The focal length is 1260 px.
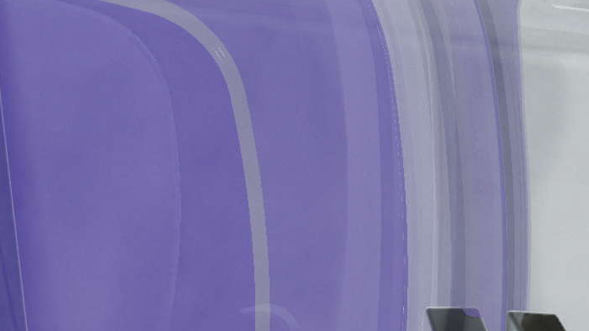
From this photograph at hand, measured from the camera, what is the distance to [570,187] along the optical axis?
0.772 feet

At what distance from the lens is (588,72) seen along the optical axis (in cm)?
23.0

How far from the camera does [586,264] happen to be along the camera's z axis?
0.24 m

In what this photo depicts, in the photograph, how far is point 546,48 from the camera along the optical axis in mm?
231

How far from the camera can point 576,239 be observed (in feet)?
0.78

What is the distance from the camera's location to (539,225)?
237 millimetres

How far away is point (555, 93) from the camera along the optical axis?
230 mm
